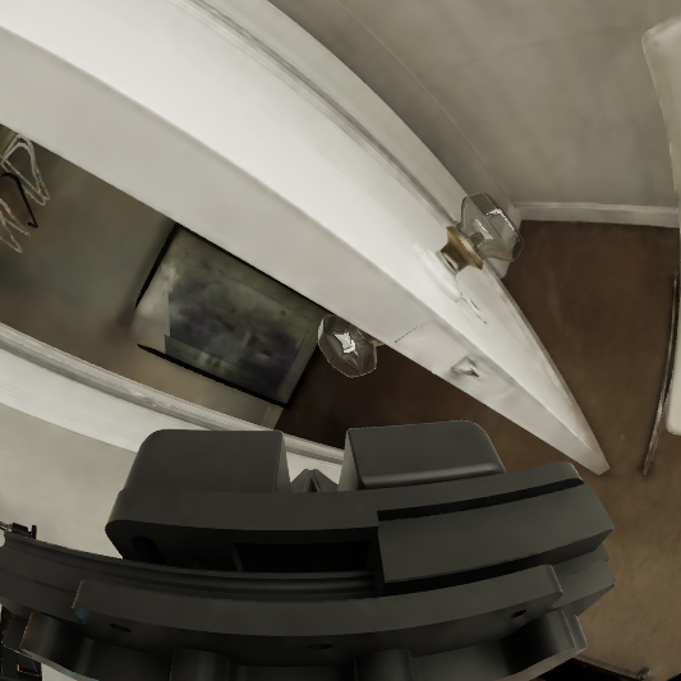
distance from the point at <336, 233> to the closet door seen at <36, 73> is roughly 12.9 centimeters
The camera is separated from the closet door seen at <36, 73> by 7.6 centimeters.
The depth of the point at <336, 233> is 15.3 centimeters.
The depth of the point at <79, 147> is 10.2 centimeters.
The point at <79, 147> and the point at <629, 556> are 114.4 centimeters apart.
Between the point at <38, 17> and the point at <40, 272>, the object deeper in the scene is the point at <40, 272>.
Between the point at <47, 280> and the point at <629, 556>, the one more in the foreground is the point at <629, 556>.
